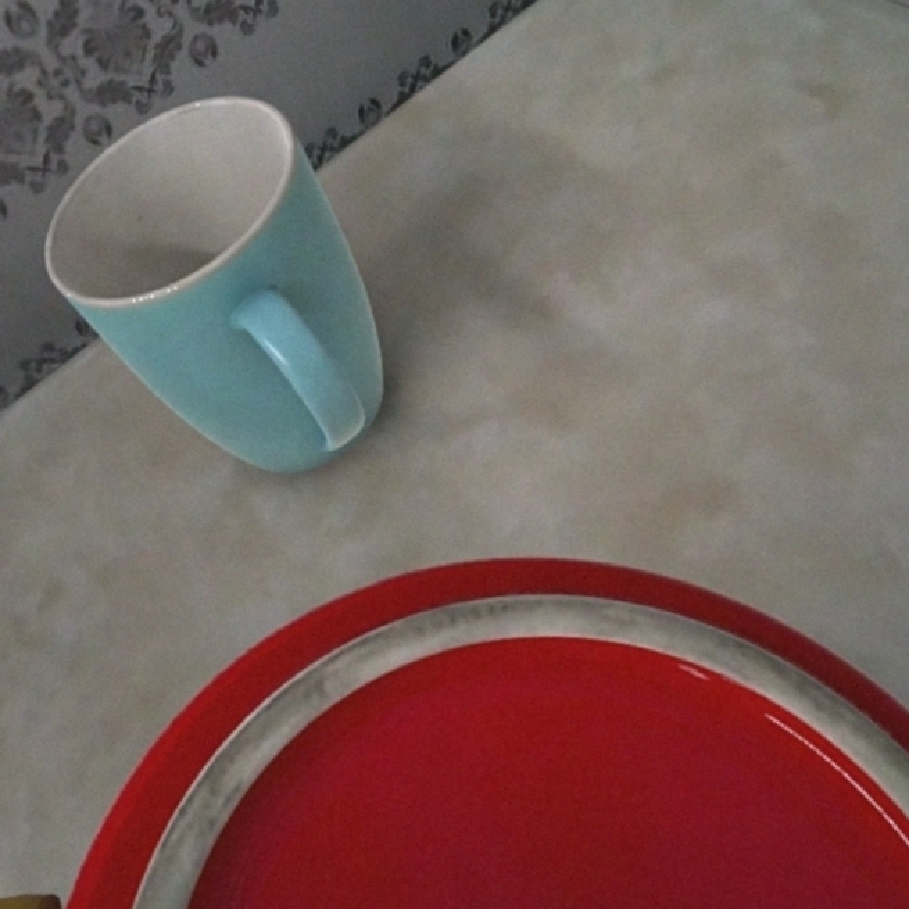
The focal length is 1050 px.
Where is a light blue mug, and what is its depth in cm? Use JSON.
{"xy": [199, 300], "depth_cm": 28.2}
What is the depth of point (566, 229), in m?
0.38
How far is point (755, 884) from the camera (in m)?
0.08
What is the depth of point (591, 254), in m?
0.37
